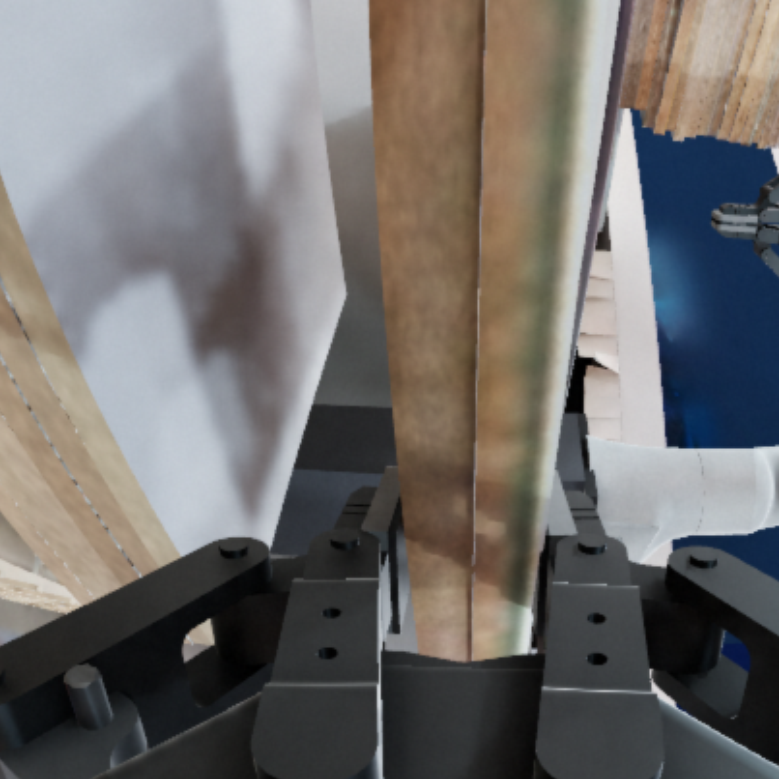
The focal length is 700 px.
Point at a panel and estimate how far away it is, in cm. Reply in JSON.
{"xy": [422, 47], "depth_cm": 7.0}
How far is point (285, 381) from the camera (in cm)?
31.0
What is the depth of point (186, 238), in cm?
20.4
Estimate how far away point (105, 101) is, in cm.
14.9
